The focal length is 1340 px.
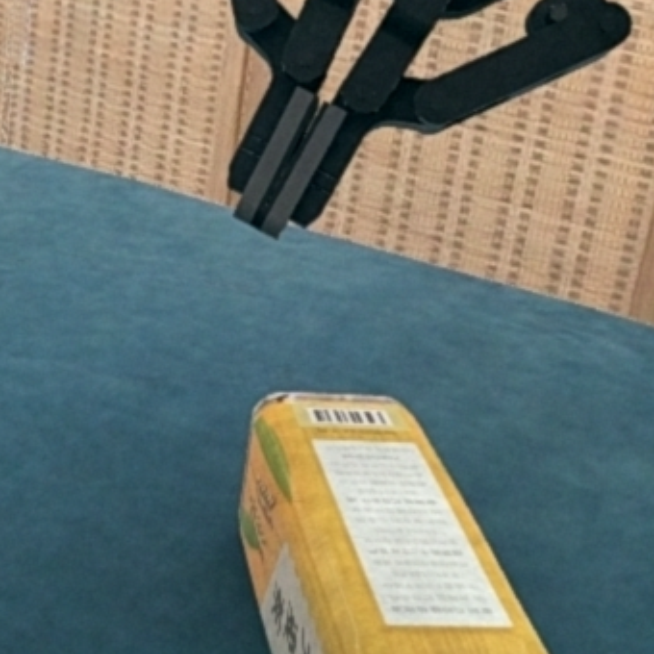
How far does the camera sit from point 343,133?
1.153 feet

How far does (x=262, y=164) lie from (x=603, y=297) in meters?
0.963

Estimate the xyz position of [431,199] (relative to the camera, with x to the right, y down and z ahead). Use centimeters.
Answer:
(10.4, -12.8, 134.6)

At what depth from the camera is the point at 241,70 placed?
1439mm

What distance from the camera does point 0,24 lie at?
1648 mm

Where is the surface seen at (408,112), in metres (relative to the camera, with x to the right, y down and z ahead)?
(0.021, -0.056, 0.352)

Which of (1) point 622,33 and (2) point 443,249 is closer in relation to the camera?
(1) point 622,33

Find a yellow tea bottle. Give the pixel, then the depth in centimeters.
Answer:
[422,651], 33.5 centimeters

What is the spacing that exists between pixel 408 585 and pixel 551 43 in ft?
0.478

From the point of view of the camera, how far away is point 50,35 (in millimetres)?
1600

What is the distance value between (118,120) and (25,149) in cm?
17.2

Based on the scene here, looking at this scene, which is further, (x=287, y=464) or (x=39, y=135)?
(x=39, y=135)

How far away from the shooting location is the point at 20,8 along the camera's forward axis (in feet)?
5.321

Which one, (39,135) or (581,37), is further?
(39,135)

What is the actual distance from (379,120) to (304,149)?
0.022 meters

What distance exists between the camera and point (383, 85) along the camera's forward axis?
1.137ft

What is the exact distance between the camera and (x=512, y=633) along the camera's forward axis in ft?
1.138

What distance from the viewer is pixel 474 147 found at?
1.306 m
